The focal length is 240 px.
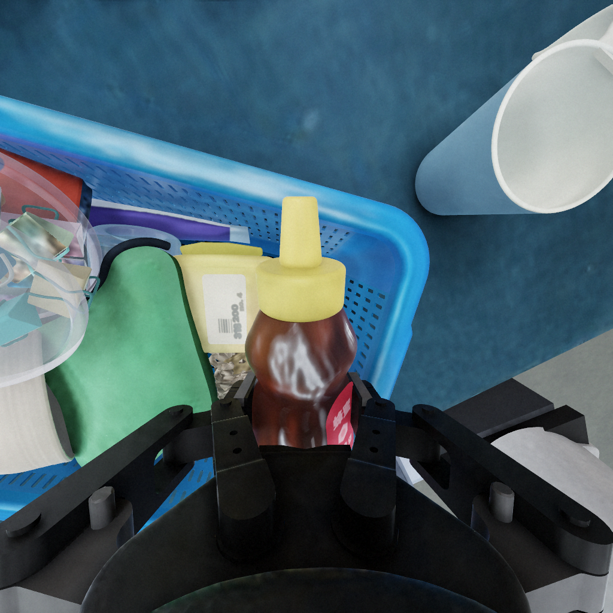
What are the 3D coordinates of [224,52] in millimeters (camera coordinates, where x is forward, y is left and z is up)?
(198, 66, 207)

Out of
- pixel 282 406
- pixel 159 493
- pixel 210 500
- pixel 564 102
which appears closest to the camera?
pixel 210 500

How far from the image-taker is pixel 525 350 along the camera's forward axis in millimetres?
284

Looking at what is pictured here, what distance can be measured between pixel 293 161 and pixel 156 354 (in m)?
0.193

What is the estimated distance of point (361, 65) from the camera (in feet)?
0.675

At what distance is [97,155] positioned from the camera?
122mm

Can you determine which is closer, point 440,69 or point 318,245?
point 318,245

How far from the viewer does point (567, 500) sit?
6.1cm

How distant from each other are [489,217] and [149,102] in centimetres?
32.7

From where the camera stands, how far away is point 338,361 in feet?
0.335

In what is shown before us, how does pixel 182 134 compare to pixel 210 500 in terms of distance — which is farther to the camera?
pixel 182 134

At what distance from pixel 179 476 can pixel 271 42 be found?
0.984 ft

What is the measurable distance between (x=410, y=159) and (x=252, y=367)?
23.5 centimetres

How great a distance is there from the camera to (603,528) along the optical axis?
54 millimetres

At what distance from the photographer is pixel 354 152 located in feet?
0.728

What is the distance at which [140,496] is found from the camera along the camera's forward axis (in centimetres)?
7.6

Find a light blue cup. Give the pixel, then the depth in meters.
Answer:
(525,132), 0.178 meters

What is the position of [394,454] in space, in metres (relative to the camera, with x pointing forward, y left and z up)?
(0.070, -0.025, -0.042)
